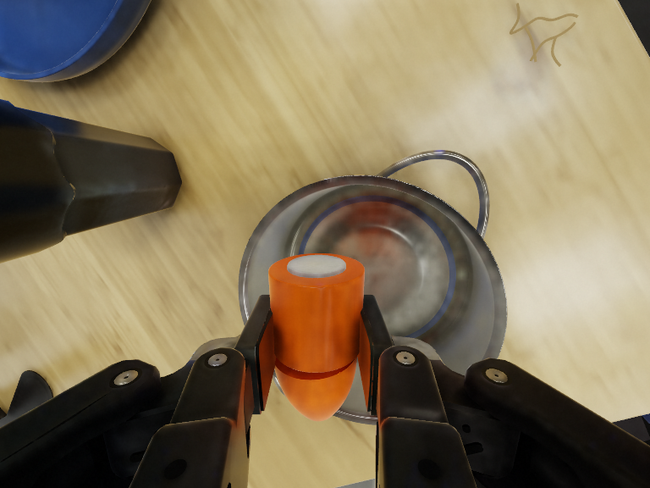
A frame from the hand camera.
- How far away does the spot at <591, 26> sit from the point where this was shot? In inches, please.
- about 5 inches
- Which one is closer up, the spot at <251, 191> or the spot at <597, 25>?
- the spot at <597, 25>
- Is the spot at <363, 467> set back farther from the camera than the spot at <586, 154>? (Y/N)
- Y
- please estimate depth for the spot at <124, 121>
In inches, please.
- about 8 inches
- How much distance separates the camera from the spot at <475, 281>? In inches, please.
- about 6 inches
